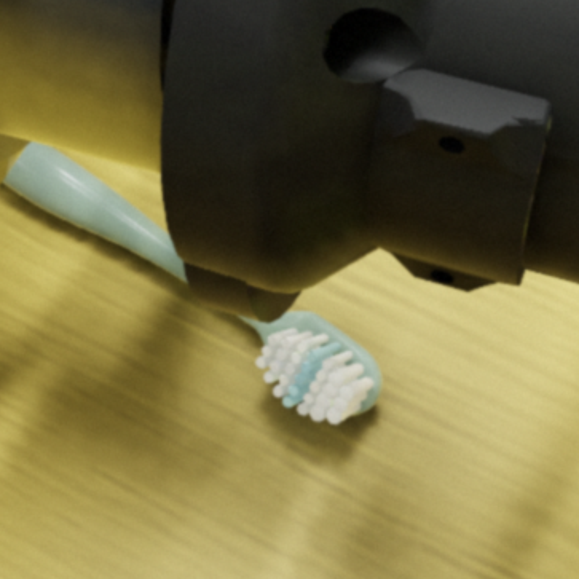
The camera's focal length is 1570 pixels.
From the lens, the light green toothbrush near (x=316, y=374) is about 292 millimeters away.
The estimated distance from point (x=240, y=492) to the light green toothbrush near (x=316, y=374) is 28 millimeters.
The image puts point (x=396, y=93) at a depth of 153 millimeters.
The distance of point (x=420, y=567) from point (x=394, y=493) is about 15 millimeters.
